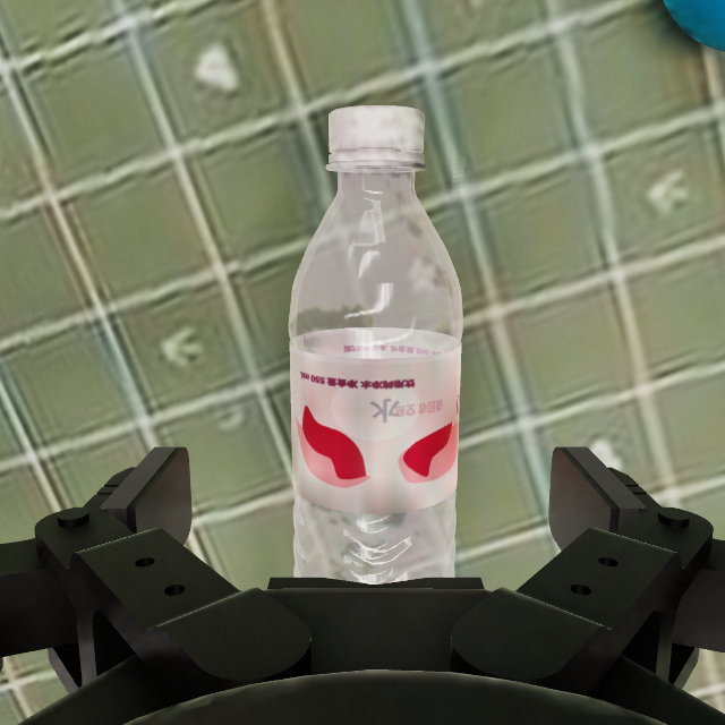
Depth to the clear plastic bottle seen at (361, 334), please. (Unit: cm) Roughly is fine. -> 20 centimetres
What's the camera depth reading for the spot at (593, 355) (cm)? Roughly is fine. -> 27 centimetres
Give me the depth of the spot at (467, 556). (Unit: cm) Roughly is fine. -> 29 centimetres
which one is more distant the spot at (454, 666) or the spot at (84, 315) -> The spot at (84, 315)
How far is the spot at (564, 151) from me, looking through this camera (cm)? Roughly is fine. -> 25 centimetres
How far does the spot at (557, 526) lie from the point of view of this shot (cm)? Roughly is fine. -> 15 centimetres
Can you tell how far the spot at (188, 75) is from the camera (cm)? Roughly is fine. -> 25 centimetres
